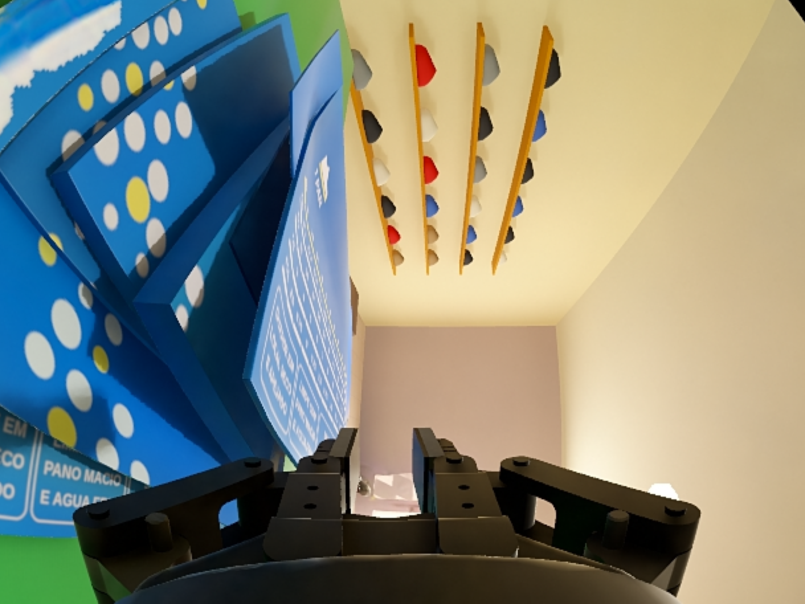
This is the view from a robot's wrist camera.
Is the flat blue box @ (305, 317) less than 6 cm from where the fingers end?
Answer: no
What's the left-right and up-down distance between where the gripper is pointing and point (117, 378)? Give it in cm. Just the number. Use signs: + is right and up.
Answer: -12.8, +2.2
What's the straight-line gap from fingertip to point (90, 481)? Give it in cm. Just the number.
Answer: 15.1
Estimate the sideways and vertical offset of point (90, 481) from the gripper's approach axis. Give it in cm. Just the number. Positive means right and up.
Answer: -14.7, -3.2
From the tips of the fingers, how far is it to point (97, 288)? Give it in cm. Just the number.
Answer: 14.6
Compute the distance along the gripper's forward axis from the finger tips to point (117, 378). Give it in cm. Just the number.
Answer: 1.6
